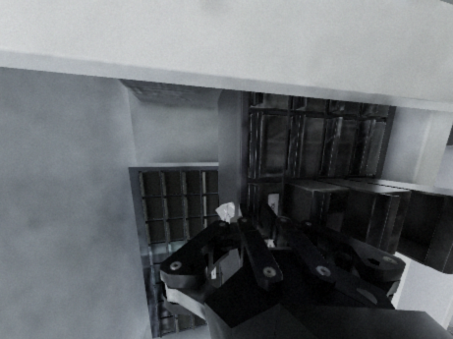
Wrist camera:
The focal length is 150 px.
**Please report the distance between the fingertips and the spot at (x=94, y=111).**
0.347 m

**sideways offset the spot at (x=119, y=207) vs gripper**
Left 0.278 m

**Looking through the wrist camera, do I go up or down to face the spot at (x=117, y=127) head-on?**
Up

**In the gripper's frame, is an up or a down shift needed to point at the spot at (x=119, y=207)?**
Down

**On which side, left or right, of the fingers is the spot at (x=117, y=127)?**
Left

